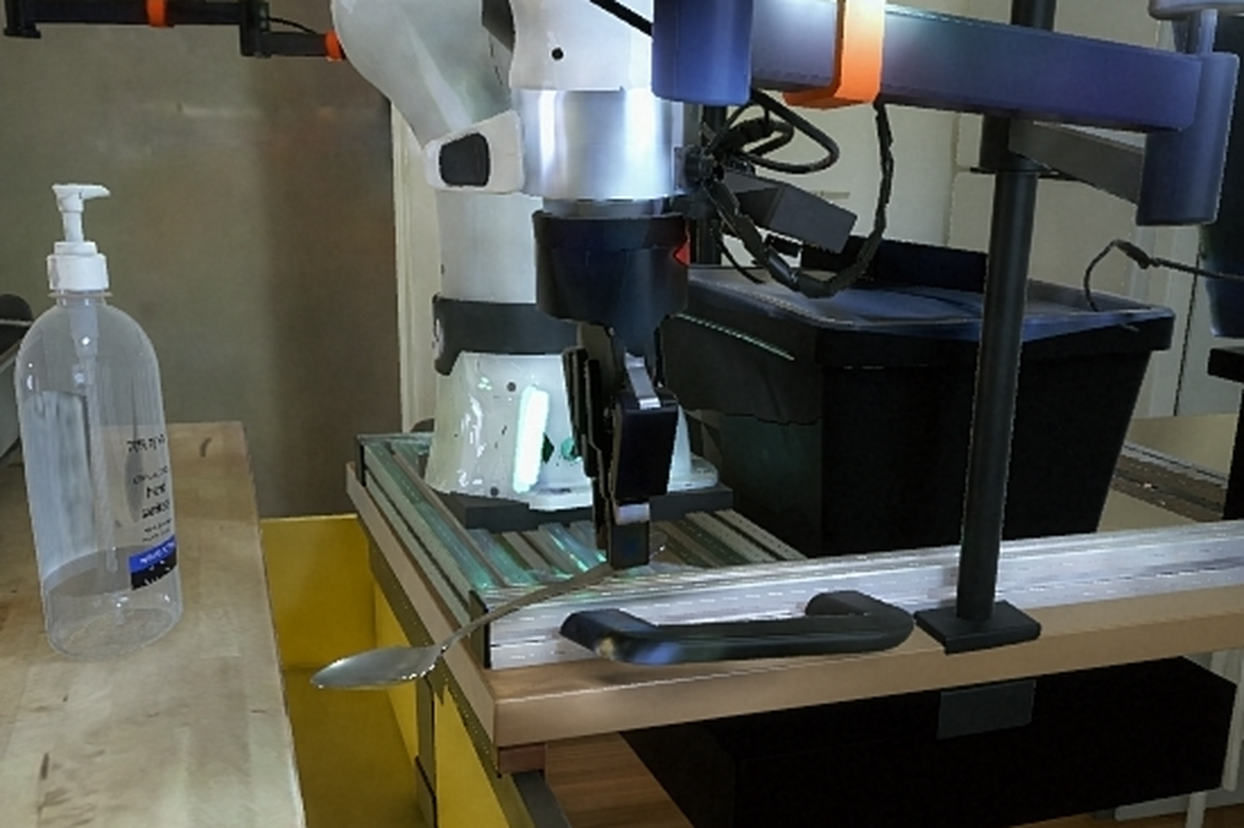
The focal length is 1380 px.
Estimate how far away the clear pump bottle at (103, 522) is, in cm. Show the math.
Real span ≈ 20.9 cm
Edges: (77, 291), (118, 653)
Span in the image = √((118 − 77)² + (653 − 291)²) = 364 px
Depth = focal length × real span ÷ span in the image = 1380 × 20.9 ÷ 364 = 79.2 cm
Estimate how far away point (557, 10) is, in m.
0.58
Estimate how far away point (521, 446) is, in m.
0.98
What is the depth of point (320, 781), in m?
1.17
